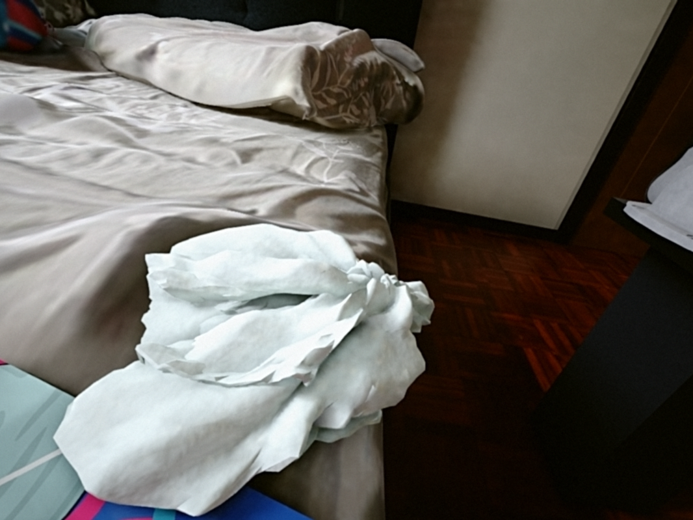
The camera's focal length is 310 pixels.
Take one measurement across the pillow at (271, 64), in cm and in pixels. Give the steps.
Real size ≈ 71.1 cm
Edges: (87, 32), (424, 92)
Size in pixels = sqrt((424 - 87)^2 + (92 - 32)^2) = 342 px
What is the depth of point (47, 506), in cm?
6.5
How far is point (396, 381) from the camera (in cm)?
9.2
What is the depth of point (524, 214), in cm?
137.3
